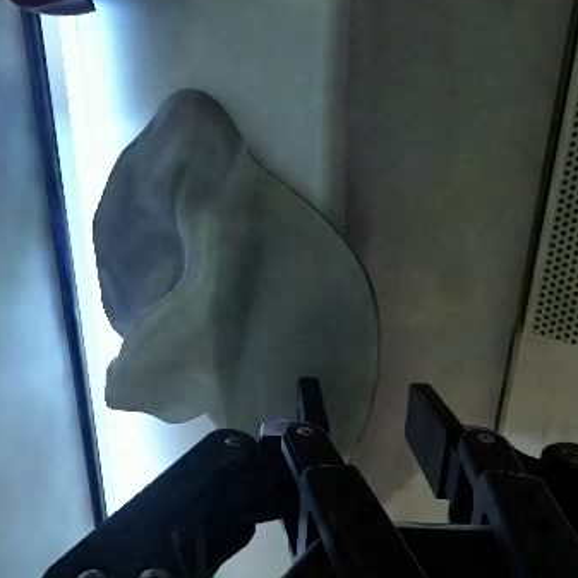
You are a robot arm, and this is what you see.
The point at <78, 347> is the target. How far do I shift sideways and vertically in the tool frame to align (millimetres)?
To line the gripper up with the point at <78, 347> in its own frame, it should move 247 mm to the left and 92 mm down.

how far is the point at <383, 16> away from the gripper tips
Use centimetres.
Close to 15.9 cm.

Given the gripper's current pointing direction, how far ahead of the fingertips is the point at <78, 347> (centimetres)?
Something like 32.4 cm.

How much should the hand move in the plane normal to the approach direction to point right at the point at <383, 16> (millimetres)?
You'd move 13 mm to the right and 144 mm up.

